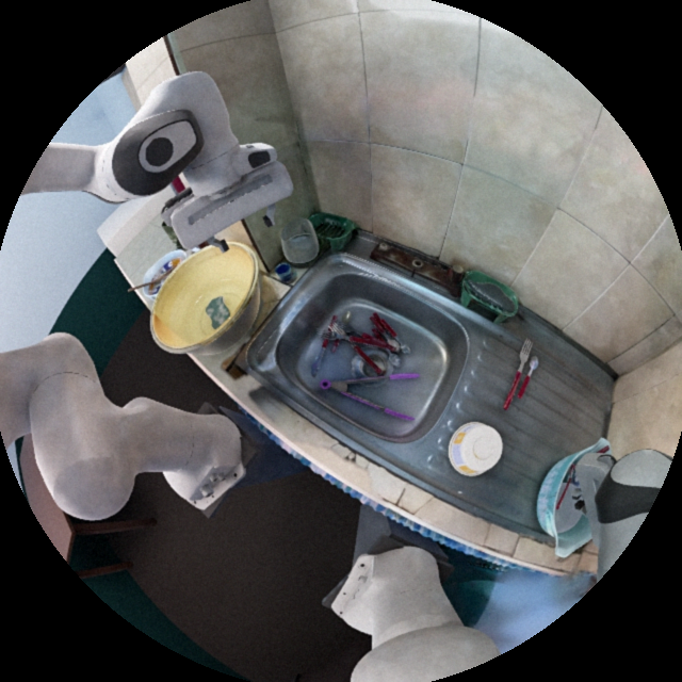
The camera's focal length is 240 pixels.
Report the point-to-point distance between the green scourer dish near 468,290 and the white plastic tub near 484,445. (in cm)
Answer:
35.0
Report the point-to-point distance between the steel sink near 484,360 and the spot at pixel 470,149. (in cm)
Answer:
44.2
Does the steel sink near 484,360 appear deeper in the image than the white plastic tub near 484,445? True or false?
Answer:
true
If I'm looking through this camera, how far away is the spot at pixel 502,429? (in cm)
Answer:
41.3
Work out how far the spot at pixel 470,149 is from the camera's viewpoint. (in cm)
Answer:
29.6
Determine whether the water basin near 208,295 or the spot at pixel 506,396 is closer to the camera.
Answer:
spot at pixel 506,396
